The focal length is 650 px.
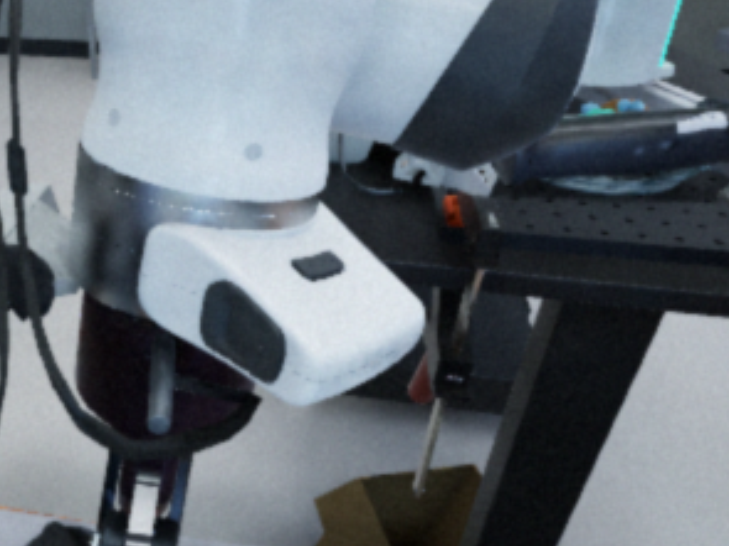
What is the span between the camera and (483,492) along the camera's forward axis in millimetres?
741

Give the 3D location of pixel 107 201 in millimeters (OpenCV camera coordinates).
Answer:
(-80, -23, 192)

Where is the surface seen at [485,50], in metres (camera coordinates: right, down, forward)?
(0.040, -0.079, 0.248)

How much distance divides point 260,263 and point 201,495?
104.9 centimetres

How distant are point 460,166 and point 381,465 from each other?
1.060 meters

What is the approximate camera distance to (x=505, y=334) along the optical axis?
1.451m

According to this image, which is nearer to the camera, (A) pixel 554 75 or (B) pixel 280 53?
(B) pixel 280 53

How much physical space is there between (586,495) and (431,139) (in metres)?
1.177

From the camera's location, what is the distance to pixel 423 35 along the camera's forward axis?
0.814ft

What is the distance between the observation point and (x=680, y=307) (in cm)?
49.3

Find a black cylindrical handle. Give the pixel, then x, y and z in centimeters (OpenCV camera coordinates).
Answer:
[653, 137], at (21.1, -10.3, 56.2)

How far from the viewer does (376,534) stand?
0.961 m

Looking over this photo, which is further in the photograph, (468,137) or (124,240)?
(468,137)

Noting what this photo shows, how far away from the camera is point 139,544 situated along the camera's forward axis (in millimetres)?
215

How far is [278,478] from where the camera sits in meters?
1.193

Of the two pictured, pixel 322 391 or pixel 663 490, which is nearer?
pixel 322 391

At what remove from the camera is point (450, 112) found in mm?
262

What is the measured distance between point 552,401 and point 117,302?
1.673ft
